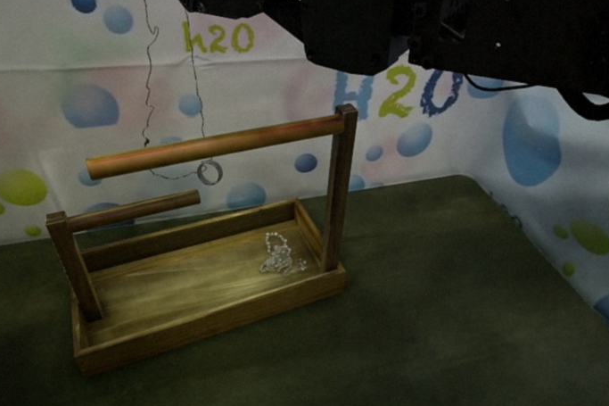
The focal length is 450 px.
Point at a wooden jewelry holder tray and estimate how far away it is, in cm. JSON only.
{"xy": [181, 264], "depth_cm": 58.6}
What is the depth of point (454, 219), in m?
0.690
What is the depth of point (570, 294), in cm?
58.8
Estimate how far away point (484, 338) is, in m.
0.529
